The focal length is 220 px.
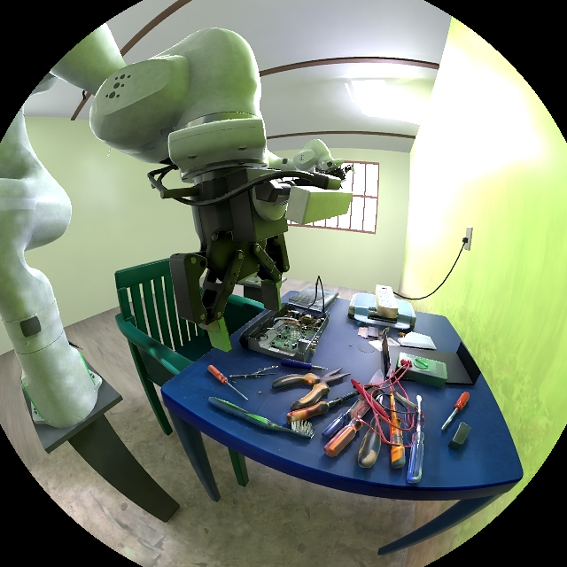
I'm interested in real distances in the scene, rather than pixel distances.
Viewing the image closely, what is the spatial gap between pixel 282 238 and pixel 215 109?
0.17 metres

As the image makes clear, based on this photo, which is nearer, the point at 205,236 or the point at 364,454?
the point at 205,236

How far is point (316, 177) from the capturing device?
13.1cm

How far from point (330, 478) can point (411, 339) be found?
0.47 m

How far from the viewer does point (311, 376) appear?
1.366 ft

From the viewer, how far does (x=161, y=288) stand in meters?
0.80

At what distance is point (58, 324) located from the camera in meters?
0.20

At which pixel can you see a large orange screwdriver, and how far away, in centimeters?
(330, 452), 24.1 centimeters

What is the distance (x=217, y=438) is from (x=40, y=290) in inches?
14.35

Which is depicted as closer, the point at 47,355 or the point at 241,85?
the point at 241,85

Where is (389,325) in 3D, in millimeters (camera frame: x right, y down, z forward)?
(336, 134, 628)

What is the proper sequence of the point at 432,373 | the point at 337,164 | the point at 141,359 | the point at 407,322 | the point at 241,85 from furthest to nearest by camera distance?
the point at 337,164 > the point at 141,359 > the point at 407,322 > the point at 432,373 > the point at 241,85

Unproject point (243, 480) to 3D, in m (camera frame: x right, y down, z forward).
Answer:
(-0.159, 0.776, 0.599)

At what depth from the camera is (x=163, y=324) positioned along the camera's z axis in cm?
82.2

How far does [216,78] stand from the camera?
0.12 metres

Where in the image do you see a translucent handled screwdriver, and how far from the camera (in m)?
(413,463), 0.197 m

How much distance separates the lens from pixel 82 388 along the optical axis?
230 millimetres

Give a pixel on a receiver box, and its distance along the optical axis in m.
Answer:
(287, 332), 0.603 m

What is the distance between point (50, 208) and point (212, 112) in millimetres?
297

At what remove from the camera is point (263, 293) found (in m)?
0.28
